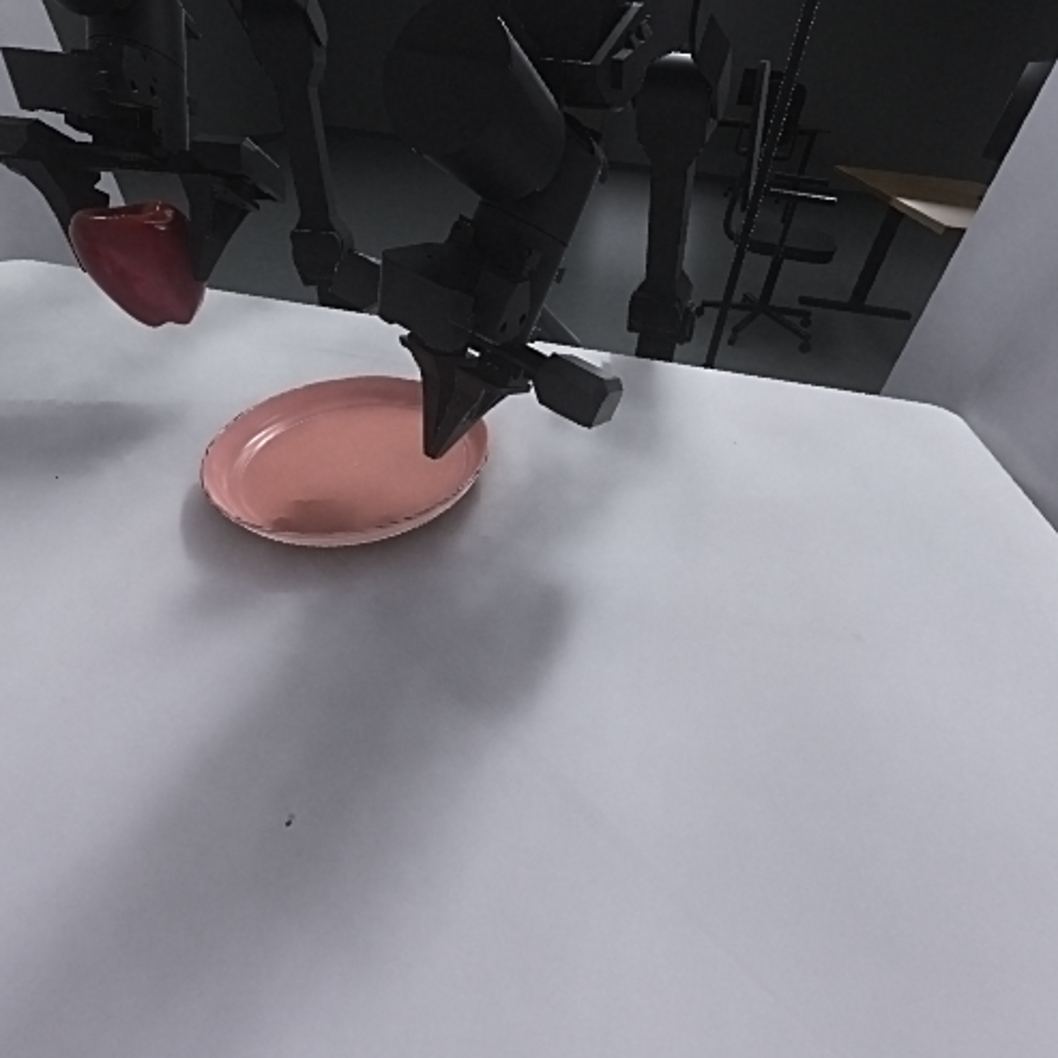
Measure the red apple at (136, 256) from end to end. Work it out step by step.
Actual size ~ 8.8 cm
Edges: (130, 204), (145, 323)
Apparent size = sqrt((145 - 130)**2 + (323 - 204)**2) = 120 px
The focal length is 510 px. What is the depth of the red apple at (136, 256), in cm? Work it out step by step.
Distance from the camera = focal length * actual size / apparent size = 510 * 8.8 / 120 = 37.4 cm
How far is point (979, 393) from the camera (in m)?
0.555
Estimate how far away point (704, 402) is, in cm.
53.2
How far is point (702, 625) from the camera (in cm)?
31.2
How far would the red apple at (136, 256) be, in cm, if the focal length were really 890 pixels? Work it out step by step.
Distance from the camera = focal length * actual size / apparent size = 890 * 8.8 / 120 = 65.3 cm
